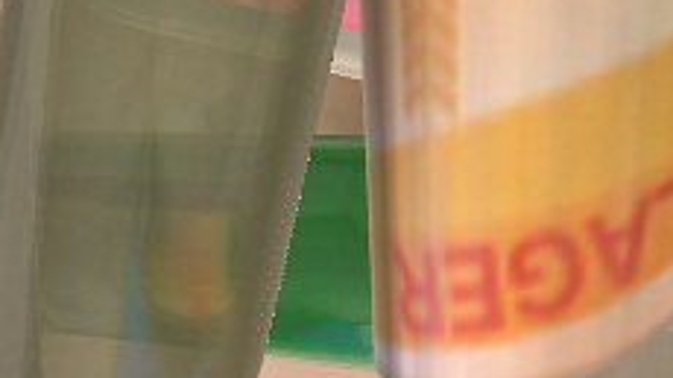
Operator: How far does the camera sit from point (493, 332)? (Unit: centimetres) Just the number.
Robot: 14.0
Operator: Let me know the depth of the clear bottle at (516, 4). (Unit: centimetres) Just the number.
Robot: 12.0
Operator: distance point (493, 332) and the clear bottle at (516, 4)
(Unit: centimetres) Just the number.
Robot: 5.6
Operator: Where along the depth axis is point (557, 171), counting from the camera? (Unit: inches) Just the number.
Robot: 5.0
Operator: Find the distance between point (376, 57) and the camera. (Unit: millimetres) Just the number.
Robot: 144
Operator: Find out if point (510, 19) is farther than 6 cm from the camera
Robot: Yes
